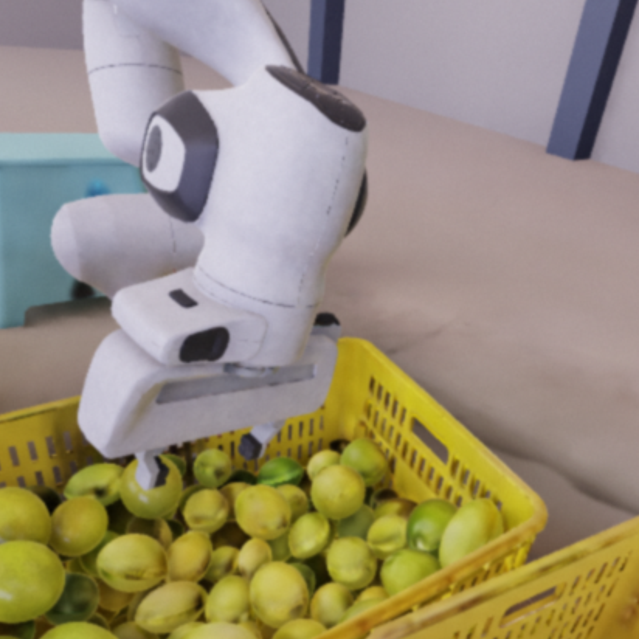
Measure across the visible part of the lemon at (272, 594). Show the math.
True span ≈ 5.1 cm
Edge pixels: (251, 604), (305, 581)
Span in pixels = √((305 − 251)² + (604 − 581)²) = 59 px
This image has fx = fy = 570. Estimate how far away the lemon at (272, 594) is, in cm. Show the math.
Distance from the camera = focal length × true span ÷ span in pixels = 570 × 5.1 ÷ 59 = 49.3 cm
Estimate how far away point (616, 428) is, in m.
1.11
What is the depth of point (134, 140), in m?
0.68
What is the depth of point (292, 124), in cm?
32.3
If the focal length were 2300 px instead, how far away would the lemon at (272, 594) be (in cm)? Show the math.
Distance from the camera = focal length × true span ÷ span in pixels = 2300 × 5.1 ÷ 59 = 198.8 cm
